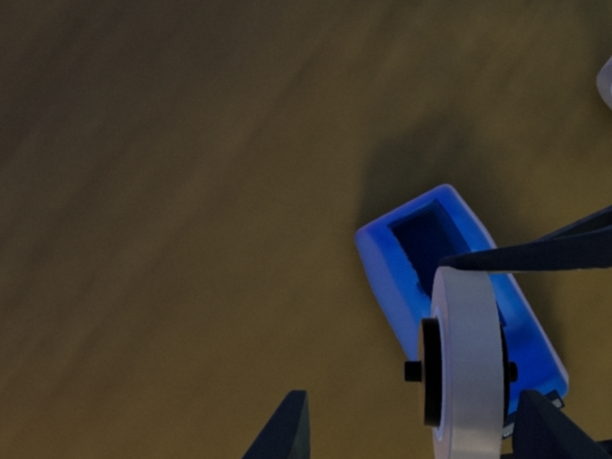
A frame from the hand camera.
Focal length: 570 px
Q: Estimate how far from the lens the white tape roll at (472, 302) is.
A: 112 millimeters
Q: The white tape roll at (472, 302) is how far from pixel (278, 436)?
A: 49 millimeters
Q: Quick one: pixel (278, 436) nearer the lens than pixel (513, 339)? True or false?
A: true
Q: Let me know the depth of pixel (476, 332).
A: 108 millimeters
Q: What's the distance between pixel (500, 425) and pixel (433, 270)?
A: 148 millimeters
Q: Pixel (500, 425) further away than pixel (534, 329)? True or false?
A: false
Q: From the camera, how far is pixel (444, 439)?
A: 115 millimeters
